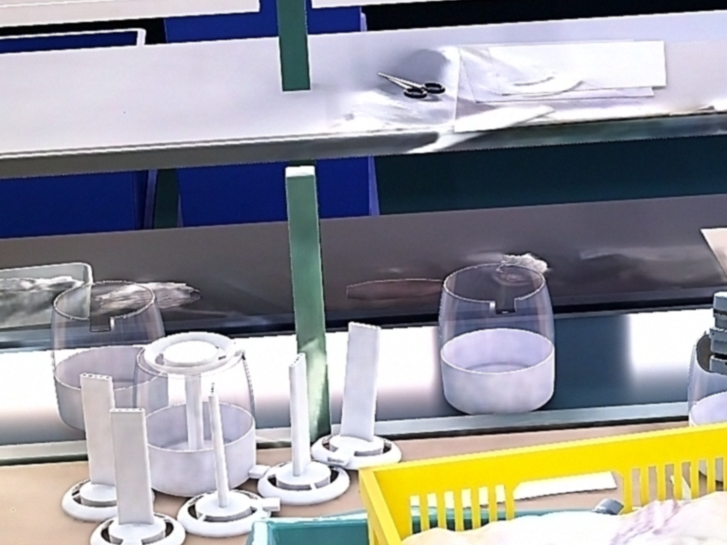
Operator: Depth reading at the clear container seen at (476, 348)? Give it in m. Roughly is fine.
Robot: 4.2 metres
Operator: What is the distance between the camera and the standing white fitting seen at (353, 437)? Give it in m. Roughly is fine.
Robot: 4.1 metres
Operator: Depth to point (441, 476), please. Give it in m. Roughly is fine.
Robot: 3.1 metres
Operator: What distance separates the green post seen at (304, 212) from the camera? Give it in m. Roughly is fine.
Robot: 4.1 metres
